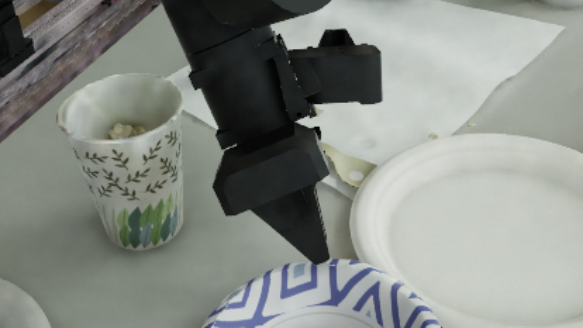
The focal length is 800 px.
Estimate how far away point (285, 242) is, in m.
0.611
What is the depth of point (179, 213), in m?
0.620
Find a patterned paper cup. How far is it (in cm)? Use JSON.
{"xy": [121, 168], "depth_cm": 55.8}
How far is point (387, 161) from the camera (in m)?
0.654
